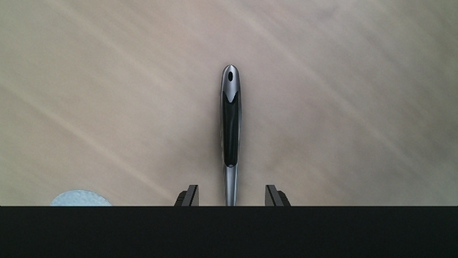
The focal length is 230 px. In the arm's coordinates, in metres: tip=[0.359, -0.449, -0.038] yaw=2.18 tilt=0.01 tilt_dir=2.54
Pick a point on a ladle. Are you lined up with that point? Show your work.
Ladle: pixel (228, 153)
Where the gripper would land: (231, 178)
Offset right in the picture: about -0.003 m
Offset up in the picture: about 0.029 m
Picture right, in the arm's axes = (cos(yaw), sin(yaw)) = (cos(2.18), sin(2.18)) = (-0.572, 0.820)
Picture up, in the arm's axes = (-sin(yaw), cos(yaw)) = (-0.820, -0.572)
Move = offset right * picture right + offset up * picture up = -0.003 * (-0.572, 0.820) + 0.029 * (-0.820, -0.572) = (-0.022, -0.019) m
Target = tip + move = (0.359, -0.449) + (-0.022, -0.019) = (0.337, -0.468) m
Distance to move = sqrt((-0.022)^2 + (-0.019)^2) = 0.029 m
Lined up (within 0.02 m)? 0.029 >= 0.02, so no
